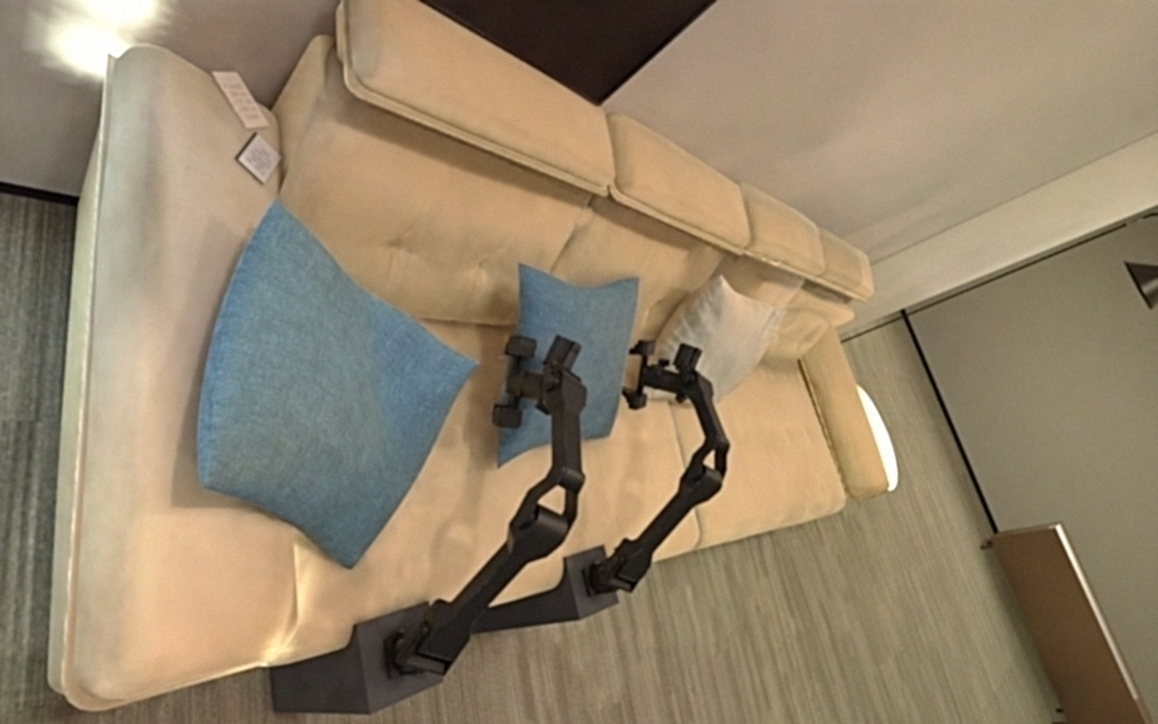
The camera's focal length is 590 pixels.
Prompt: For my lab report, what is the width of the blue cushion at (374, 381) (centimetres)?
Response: roughly 35.7 cm

